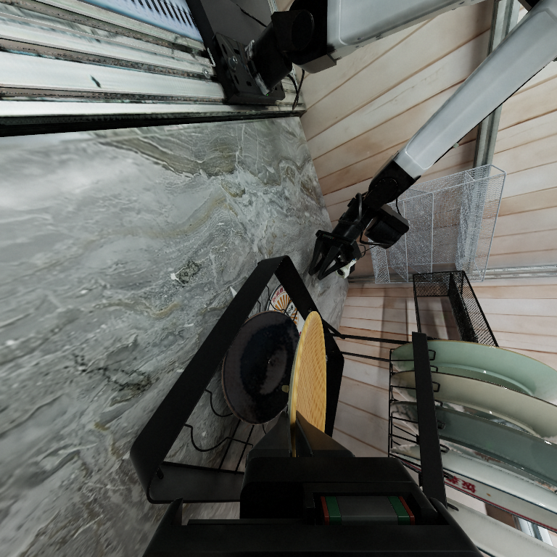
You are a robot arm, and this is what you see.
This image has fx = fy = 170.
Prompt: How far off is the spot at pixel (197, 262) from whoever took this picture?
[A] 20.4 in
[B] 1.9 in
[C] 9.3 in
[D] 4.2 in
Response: [C] 9.3 in

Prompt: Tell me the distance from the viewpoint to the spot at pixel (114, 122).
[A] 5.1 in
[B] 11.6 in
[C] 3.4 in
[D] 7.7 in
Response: [D] 7.7 in

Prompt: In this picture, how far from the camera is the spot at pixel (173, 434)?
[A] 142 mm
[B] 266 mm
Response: [A] 142 mm

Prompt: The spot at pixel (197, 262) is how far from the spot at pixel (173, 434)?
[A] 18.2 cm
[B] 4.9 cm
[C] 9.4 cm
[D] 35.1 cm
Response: [A] 18.2 cm

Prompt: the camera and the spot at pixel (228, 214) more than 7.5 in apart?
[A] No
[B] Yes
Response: [B] Yes

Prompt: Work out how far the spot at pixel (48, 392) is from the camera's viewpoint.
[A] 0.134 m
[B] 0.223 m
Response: [A] 0.134 m

